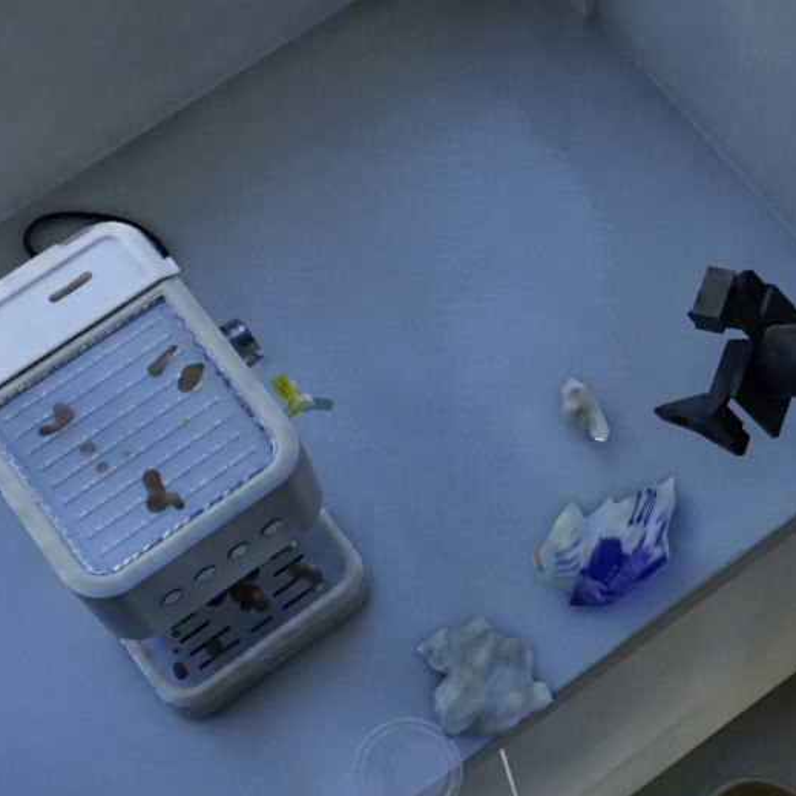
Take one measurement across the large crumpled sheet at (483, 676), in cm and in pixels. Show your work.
True span ~ 9.3 cm
Opposite edges: (467, 624), (502, 734)
Span in pixels = sqrt((502 - 467)**2 + (734 - 624)**2) = 115 px
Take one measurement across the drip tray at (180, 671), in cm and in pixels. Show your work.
True span ~ 16.9 cm
Opposite edges: (159, 669), (337, 549)
Span in pixels = sqrt((337 - 159)**2 + (669 - 549)**2) = 215 px
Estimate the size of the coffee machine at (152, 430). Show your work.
True span ~ 37.0 cm
Opposite edges: (26, 262), (309, 641)
Span in pixels = sqrt((309 - 26)**2 + (641 - 262)**2) = 473 px
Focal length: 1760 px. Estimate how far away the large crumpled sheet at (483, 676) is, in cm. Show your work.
Depth = focal length * true span / span in pixels = 1760 * 9.3 / 115 = 142.3 cm
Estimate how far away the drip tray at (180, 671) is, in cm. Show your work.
Depth = focal length * true span / span in pixels = 1760 * 16.9 / 215 = 138.3 cm
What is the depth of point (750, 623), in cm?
176.4
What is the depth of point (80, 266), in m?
1.25
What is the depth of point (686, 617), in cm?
157.3
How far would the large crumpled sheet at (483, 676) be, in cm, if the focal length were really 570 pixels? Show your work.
Depth = focal length * true span / span in pixels = 570 * 9.3 / 115 = 46.1 cm
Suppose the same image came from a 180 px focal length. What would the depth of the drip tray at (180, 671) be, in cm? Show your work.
Depth = focal length * true span / span in pixels = 180 * 16.9 / 215 = 14.1 cm
